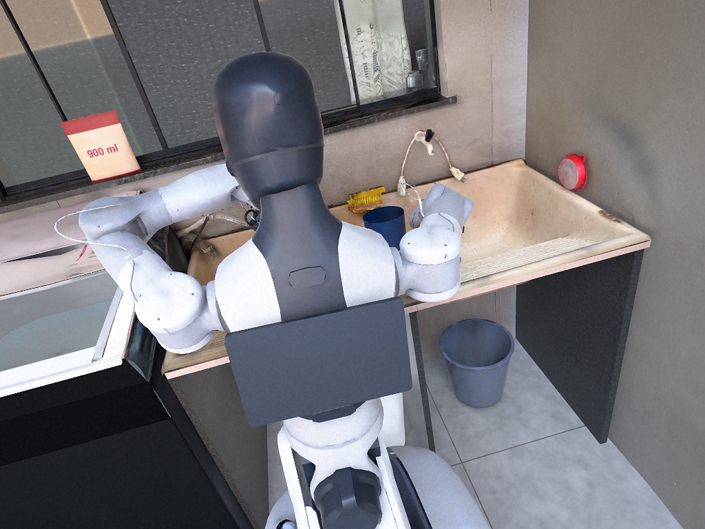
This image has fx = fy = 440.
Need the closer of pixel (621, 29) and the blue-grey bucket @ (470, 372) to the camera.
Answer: pixel (621, 29)
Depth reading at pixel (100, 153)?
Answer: 1.36 m
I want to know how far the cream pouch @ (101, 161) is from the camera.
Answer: 1.37 m
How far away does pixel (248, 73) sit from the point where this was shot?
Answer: 0.59 m
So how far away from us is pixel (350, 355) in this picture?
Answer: 0.68 m
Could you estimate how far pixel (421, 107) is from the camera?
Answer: 1.45 m
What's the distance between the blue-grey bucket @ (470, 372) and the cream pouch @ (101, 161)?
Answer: 1.46 m
